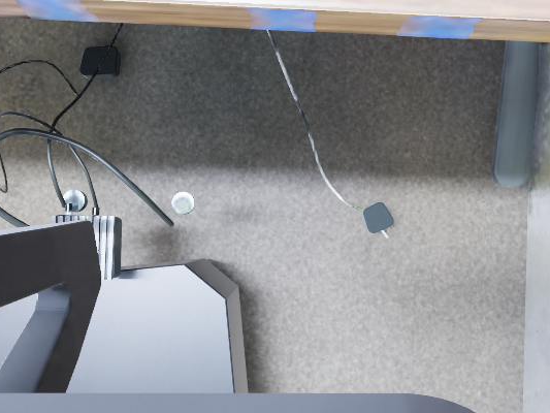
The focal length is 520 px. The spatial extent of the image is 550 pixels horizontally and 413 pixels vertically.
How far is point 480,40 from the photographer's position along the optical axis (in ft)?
3.58

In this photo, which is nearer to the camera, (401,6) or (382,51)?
(401,6)

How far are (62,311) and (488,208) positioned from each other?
43.05 inches

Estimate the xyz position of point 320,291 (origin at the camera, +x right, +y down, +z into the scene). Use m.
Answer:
(0.094, 0.177, 1.067)

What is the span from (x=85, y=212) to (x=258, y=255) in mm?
374

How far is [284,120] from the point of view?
1090 mm

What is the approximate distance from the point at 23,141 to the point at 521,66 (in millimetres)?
1052

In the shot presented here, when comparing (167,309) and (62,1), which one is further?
(167,309)

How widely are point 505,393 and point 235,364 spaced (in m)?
0.58

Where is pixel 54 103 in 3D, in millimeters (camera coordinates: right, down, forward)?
(-467, -217, 1101)

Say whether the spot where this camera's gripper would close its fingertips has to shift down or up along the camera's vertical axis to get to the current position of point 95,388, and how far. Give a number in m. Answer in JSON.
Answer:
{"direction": "down", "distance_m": 0.277}

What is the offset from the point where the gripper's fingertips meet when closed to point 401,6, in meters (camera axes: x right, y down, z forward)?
(0.039, -0.092, 0.111)

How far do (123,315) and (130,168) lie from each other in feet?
1.22

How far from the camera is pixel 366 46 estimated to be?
1.09 m

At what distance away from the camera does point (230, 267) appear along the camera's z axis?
1074mm

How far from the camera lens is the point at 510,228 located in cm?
106.7

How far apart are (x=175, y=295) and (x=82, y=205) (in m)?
0.20

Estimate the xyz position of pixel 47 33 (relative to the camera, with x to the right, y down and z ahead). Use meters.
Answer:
(-0.484, -0.369, 1.110)

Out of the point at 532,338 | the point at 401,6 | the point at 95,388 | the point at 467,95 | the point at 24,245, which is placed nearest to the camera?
the point at 24,245

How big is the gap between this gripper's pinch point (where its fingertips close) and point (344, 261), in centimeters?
98.2

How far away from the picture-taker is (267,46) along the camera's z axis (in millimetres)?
1099

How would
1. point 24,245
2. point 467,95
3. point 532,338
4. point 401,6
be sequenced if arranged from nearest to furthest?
point 24,245, point 401,6, point 532,338, point 467,95

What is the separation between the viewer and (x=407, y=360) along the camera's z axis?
1.06 metres

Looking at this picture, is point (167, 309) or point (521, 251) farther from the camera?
point (521, 251)

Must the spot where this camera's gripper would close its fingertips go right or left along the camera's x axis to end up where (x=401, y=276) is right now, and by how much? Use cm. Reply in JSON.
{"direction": "right", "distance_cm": 25.0}

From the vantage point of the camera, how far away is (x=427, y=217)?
1.07m

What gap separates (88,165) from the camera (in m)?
1.09
